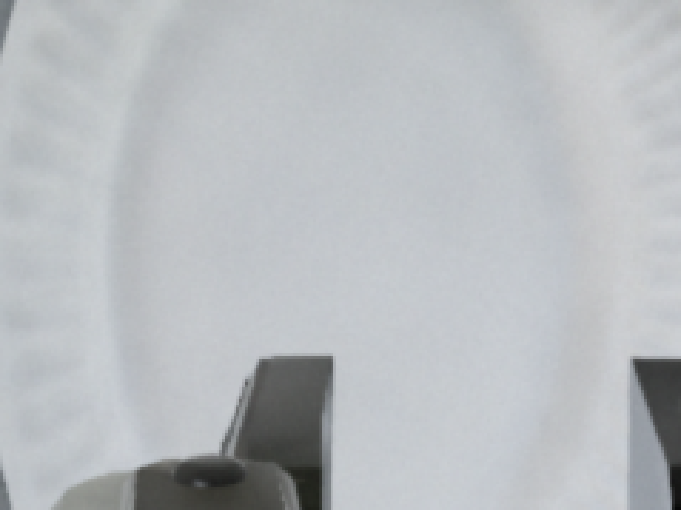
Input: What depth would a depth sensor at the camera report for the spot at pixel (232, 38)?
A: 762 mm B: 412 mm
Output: B
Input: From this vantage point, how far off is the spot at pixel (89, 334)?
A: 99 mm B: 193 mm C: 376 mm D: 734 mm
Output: C
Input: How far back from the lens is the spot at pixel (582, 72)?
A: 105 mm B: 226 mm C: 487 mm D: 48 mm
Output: C
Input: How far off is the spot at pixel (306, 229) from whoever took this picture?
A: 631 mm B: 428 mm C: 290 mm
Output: B
